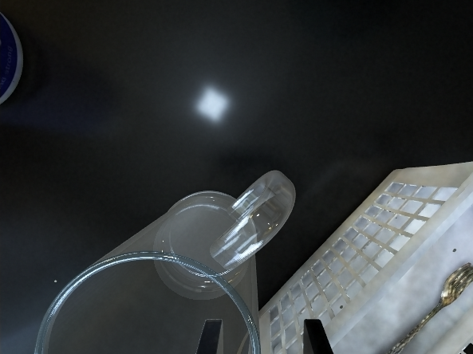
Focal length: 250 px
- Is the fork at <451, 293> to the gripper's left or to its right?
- Right
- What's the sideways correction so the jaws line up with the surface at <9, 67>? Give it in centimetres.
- Left by 22.1 centimetres
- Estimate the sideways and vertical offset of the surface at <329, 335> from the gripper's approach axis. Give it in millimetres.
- Right by 36 millimetres; down by 17 millimetres
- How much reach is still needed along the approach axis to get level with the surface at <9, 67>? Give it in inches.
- Approximately 4.7 inches
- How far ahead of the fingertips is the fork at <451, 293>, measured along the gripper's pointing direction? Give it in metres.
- Approximately 0.138 metres
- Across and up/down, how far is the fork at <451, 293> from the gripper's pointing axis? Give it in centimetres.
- Right by 19.3 centimetres; down by 5.8 centimetres
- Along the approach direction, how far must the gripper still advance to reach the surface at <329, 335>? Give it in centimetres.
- Approximately 2.6 centimetres
